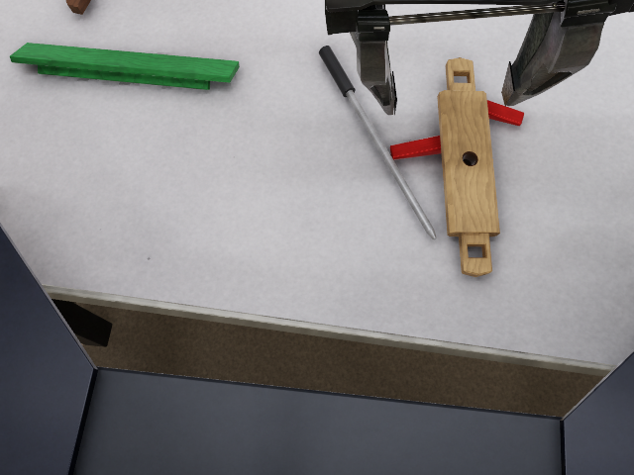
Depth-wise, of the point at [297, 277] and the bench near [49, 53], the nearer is the point at [297, 277].
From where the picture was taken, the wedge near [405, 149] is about 0.434 m away.
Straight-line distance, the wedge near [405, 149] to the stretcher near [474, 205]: 0.068 m.
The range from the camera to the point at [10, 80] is 0.492 m.
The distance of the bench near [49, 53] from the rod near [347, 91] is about 0.253 m.
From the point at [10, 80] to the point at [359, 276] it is 0.344 m.
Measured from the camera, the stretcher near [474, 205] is 0.404 m away.
